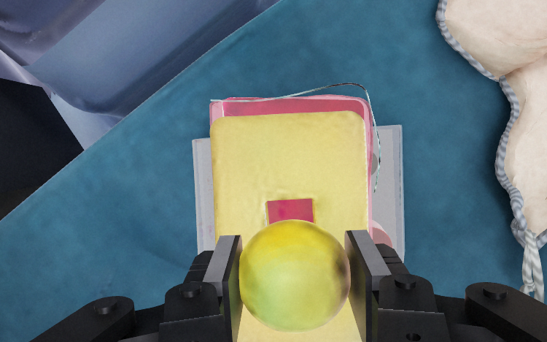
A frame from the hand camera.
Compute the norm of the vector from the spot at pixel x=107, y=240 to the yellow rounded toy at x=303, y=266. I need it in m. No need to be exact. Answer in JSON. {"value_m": 0.21}
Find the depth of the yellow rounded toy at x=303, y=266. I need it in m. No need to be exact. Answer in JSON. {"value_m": 0.13}
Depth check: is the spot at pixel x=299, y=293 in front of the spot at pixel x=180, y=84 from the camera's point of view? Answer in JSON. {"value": true}
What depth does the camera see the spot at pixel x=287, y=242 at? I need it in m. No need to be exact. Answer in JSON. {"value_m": 0.14}
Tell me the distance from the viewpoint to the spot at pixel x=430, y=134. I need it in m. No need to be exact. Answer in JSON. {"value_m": 0.29}
